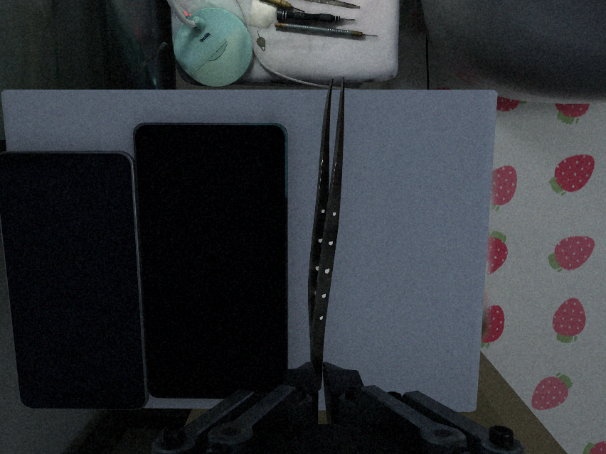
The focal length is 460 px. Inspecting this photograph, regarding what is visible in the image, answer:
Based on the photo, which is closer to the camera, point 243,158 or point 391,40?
point 243,158

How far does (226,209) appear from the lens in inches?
9.99

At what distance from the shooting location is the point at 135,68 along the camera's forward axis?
0.758m

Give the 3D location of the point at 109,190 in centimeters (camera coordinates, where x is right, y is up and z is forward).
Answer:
(-10.6, 2.0, 25.2)

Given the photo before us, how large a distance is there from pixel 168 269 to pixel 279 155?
90mm

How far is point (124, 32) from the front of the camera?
71.2cm

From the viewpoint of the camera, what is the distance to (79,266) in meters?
0.261

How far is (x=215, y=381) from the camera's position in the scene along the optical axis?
0.274m

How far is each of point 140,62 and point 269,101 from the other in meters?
0.627

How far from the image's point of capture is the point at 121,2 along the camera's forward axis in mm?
696

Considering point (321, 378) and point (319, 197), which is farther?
point (321, 378)

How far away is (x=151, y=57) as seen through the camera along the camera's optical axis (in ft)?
1.936

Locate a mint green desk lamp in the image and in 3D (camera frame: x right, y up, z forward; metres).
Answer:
[222,50], at (-0.126, 0.278, 0.718)

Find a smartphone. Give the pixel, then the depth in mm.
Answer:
[68, 303], 266 mm

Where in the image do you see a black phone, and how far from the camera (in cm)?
(228,195), 25.2 cm

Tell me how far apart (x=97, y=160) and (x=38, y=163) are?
0.108 ft

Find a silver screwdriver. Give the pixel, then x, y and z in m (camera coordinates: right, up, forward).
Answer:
(292, 27), at (-0.016, 0.316, 0.720)

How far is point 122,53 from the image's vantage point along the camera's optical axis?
705mm

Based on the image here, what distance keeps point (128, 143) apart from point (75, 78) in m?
0.724

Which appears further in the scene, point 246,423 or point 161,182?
point 161,182

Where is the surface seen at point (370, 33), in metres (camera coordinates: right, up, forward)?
(0.107, 0.309, 0.726)
